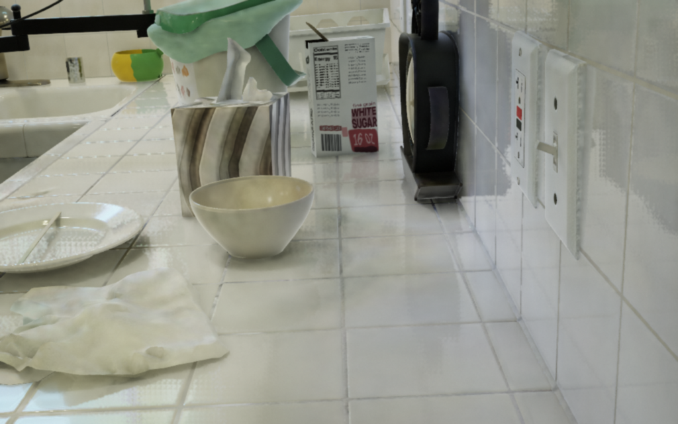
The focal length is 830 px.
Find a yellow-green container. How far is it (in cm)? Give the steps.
Location: (126, 68)
Opposite edges: (111, 66), (164, 64)
Apparent size = √((164 - 111)² + (66 - 64)²) = 53 px
Physical size ≈ 13.0 cm
Depth = focal length × physical size / apparent size = 830 × 13.0 / 53 = 203.6 cm
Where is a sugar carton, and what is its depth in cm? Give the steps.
Location: (349, 128)
Opposite edges: (339, 37), (346, 154)
Apparent size = √((346 - 339)² + (154 - 37)²) = 117 px
Physical size ≈ 17.2 cm
Depth = focal length × physical size / apparent size = 830 × 17.2 / 117 = 122.0 cm
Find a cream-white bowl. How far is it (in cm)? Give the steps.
Location: (224, 207)
Opposite edges: (195, 217), (306, 217)
Apparent size = 306 - 195 = 111 px
Physical size ≈ 10.8 cm
Depth = focal length × physical size / apparent size = 830 × 10.8 / 111 = 80.8 cm
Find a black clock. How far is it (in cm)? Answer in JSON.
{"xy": [434, 114], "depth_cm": 90.7}
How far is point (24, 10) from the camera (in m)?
2.178
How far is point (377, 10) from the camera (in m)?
2.118
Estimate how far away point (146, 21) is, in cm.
138.2
